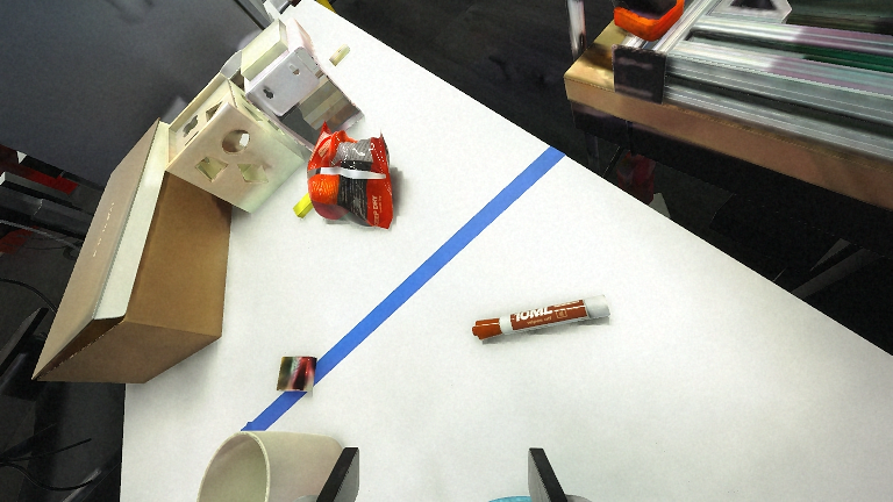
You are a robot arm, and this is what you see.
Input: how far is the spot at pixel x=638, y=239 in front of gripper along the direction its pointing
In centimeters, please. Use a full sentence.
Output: The along-axis distance from the fingertips to the spot at pixel x=638, y=239 works out to 12.2cm.
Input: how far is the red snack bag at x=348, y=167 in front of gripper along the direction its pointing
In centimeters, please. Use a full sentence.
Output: The along-axis distance from the fingertips to the red snack bag at x=348, y=167 works out to 24.3cm.
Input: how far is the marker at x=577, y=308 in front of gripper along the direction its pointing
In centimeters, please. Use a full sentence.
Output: The along-axis distance from the fingertips to the marker at x=577, y=308 works out to 10.4cm.
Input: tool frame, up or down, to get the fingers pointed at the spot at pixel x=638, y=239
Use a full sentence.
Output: For pointing at the spot at pixel x=638, y=239, the required vertical shift in gripper coordinates is up.
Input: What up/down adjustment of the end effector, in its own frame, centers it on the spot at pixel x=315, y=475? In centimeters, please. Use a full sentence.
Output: The up/down move of the end effector in its own frame that lines it up with the spot at pixel x=315, y=475 is 9.5cm down.
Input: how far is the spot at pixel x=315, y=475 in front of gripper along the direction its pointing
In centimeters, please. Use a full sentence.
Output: The along-axis distance from the fingertips to the spot at pixel x=315, y=475 works out to 10.8cm.
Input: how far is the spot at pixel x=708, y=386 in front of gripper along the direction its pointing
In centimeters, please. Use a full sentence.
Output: The along-axis distance from the fingertips to the spot at pixel x=708, y=386 works out to 6.1cm.
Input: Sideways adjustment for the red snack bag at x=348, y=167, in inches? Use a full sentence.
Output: Compared with the fingertips, the red snack bag at x=348, y=167 sits off to the side by 4.8in left.
